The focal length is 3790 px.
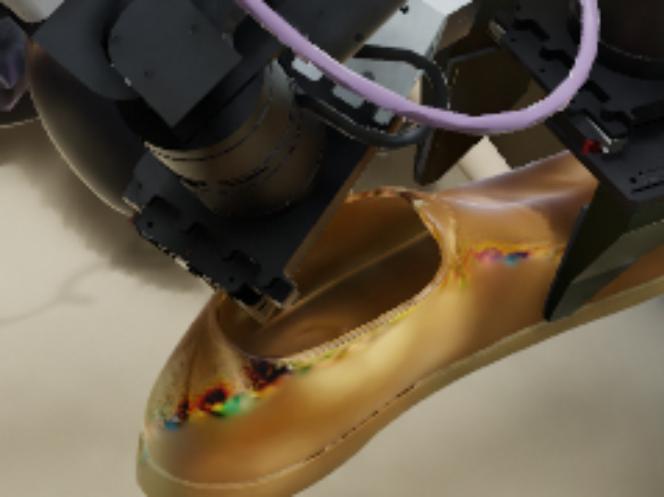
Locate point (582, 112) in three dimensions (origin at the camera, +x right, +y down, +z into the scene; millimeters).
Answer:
(98, -54, 1502)

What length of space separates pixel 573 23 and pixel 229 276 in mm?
179

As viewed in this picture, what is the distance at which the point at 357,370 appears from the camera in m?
1.49

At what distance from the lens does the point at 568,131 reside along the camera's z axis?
4.939 ft

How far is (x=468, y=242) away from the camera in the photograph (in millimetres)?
1507

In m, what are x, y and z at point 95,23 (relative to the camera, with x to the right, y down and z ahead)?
(-0.081, -0.077, 1.300)

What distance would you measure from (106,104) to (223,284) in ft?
1.20

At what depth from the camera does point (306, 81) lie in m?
1.47

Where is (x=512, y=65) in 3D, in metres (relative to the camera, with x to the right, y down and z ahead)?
(0.075, -0.076, 1.581)

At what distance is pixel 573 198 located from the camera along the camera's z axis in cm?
156.6

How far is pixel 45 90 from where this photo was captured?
6.095 ft

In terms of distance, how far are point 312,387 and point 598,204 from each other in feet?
0.44

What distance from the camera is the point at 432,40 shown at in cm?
145.1

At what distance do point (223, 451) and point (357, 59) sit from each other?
0.537 ft

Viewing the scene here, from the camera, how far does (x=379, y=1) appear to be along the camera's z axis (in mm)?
1371

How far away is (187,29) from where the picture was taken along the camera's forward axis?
4.315ft
